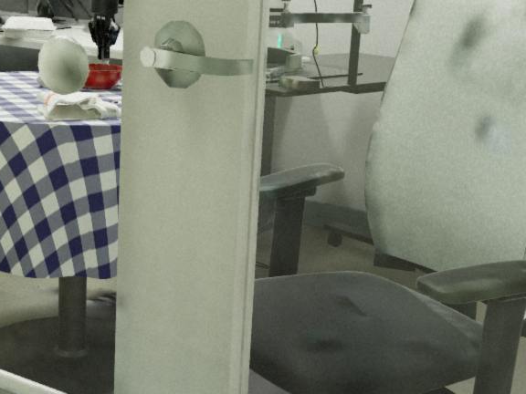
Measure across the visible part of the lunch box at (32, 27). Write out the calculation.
Physical size ≈ 23.0 cm
Edge pixels: (0, 27), (56, 27)
Size in the image = 56 - 0 = 56 px
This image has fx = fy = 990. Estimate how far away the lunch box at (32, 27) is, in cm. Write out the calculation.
Depth = focal length * physical size / size in the image = 990 * 23.0 / 56 = 406.6 cm
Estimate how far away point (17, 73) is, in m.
2.949
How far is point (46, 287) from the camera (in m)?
3.303
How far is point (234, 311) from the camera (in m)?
1.257
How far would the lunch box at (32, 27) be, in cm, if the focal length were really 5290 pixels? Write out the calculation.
Depth = focal length * physical size / size in the image = 5290 * 23.0 / 56 = 2172.7 cm
